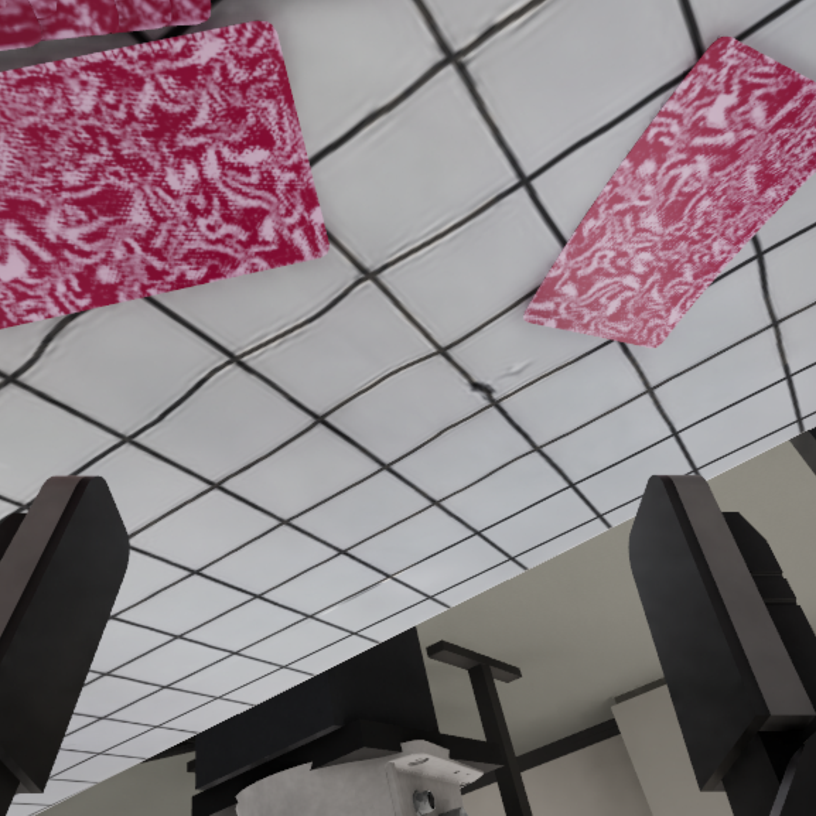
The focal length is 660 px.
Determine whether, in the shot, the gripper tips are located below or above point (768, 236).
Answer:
below
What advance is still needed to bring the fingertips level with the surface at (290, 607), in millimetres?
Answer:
98 millimetres
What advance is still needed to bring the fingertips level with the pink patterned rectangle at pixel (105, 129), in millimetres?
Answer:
62 millimetres
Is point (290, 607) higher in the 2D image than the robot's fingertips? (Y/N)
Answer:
N
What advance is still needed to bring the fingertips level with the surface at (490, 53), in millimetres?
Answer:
78 millimetres
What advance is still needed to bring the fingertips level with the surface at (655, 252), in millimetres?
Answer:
98 millimetres
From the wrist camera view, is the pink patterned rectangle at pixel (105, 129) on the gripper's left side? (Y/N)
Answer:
Y
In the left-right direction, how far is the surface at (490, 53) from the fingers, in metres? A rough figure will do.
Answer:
0.02 metres right
